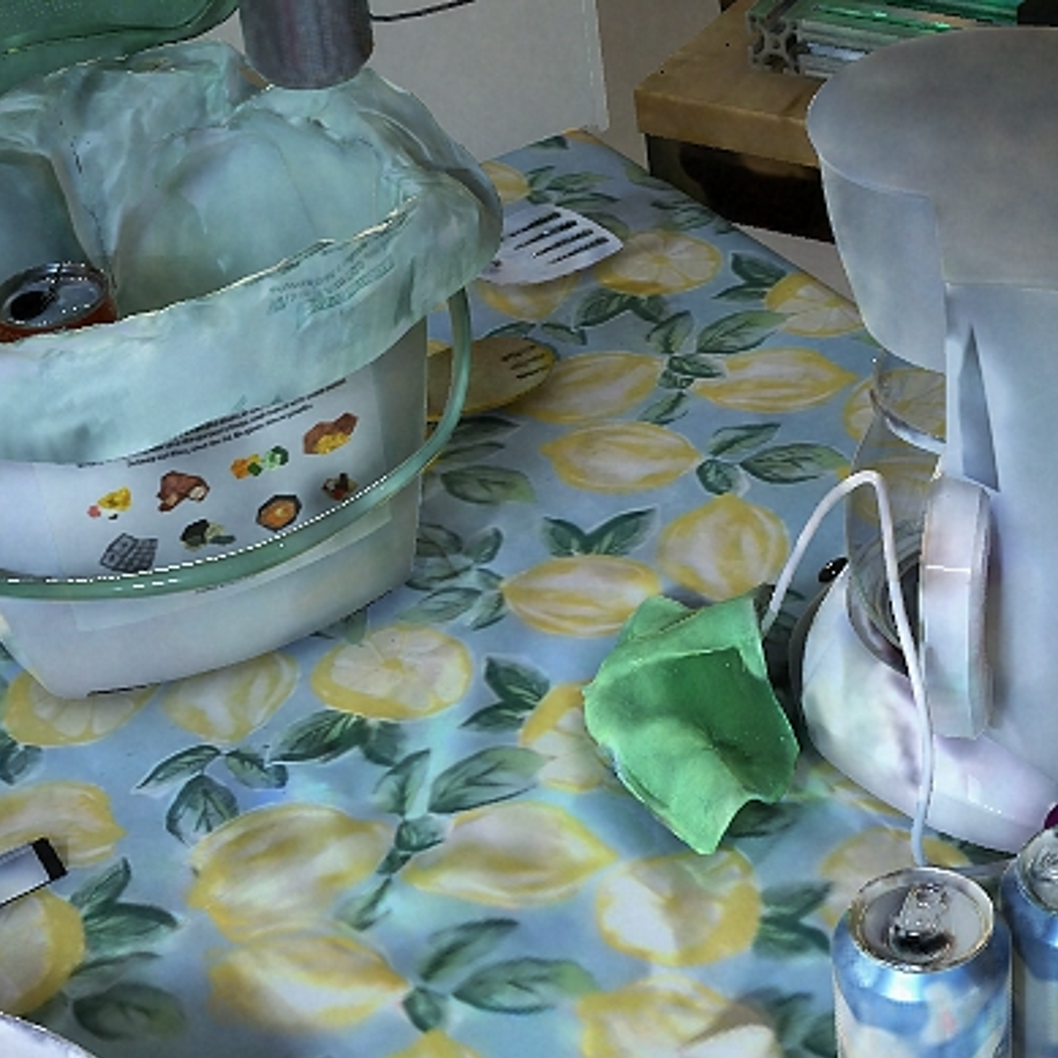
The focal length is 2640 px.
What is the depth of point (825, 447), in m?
1.42
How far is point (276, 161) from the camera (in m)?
1.31
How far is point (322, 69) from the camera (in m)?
1.16
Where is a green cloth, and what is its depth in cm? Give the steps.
Pixel: (713, 711)
Endpoints: (593, 736), (783, 710)
Size in the image = √((783 - 593)² + (736 - 710)²) = 192 px
True size ≈ 9.0 cm
Distance from the camera = focal length × true size / size in the image = 2640 × 9.0 / 192 = 123.8 cm
